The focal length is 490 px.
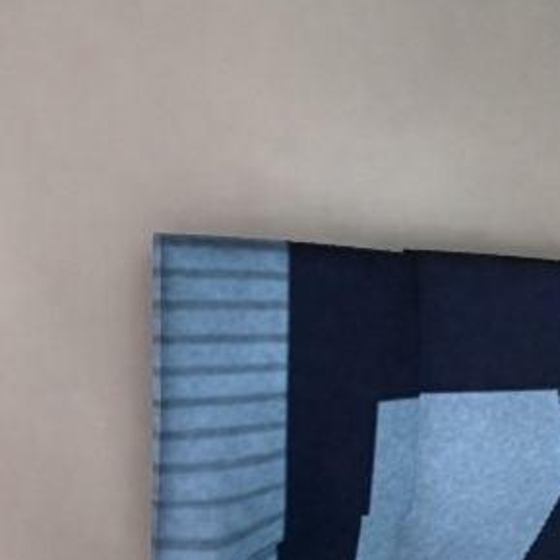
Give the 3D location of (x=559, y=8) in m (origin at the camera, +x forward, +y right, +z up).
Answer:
(0.150, 0.108, 0.105)

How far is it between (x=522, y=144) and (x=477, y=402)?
0.278 ft

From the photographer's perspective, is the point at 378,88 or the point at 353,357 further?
the point at 378,88

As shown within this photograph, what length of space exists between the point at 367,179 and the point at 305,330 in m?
0.05

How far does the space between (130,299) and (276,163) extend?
0.193 feet

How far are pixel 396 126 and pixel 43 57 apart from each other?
113 millimetres

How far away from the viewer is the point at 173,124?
141 mm

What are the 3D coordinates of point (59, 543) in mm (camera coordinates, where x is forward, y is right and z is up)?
(141, -75, -91)

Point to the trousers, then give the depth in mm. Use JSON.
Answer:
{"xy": [347, 400], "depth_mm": 124}

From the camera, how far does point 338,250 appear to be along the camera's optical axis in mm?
124

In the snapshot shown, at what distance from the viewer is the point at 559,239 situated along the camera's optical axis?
0.15 m

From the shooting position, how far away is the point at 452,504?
0.14 metres

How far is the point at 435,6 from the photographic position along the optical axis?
0.15 meters

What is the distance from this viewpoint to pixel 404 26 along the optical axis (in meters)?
0.15

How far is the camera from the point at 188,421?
0.10 metres

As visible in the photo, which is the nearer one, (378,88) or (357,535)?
(357,535)

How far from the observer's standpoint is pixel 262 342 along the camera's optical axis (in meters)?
0.11
